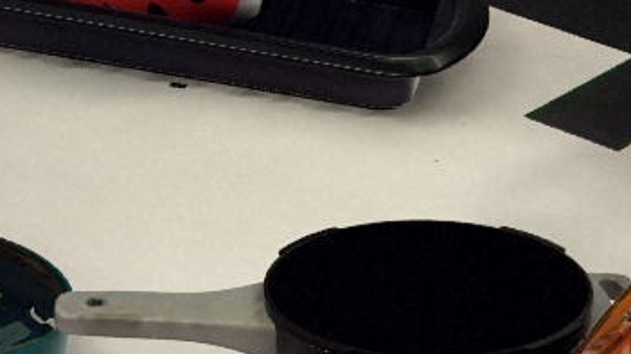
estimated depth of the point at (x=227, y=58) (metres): 1.5
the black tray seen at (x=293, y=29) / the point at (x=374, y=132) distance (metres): 0.1
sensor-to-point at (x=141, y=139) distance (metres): 1.4
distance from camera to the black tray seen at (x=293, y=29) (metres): 1.6
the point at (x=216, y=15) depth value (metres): 1.5
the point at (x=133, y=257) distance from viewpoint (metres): 1.3
